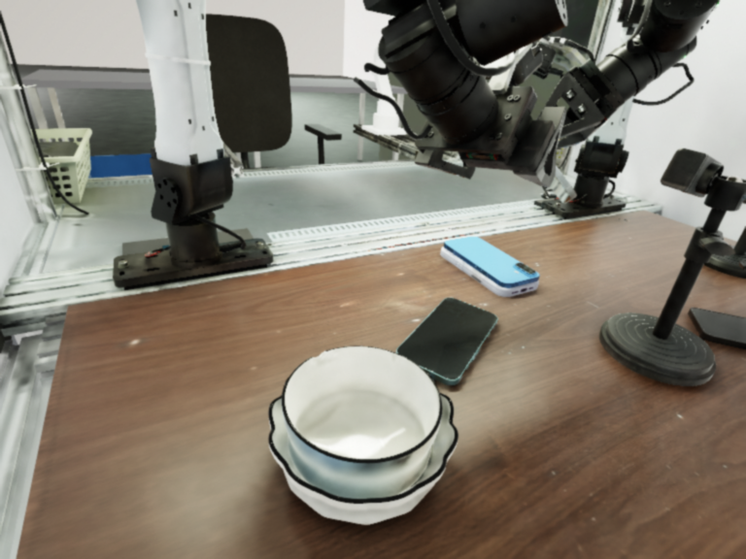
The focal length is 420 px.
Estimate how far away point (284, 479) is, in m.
0.312
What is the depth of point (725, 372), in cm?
45.5
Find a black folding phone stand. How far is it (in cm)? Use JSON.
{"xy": [705, 326], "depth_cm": 51.8}
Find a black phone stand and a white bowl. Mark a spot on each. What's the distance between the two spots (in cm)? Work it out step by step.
Black phone stand: pixel (637, 340), depth ≈ 46.2 cm
White bowl: pixel (343, 403), depth ≈ 35.9 cm
Difference in the image plane ≈ 31.9 cm
Depth difference = 46.2 - 35.9 = 10.3 cm
Straight-line distance = √(difference in the image plane² + depth difference²) = √(31.9² + 10.3²) = 33.5 cm
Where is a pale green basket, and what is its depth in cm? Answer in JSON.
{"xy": [77, 164], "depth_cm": 75.0}
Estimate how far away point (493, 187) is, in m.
1.029
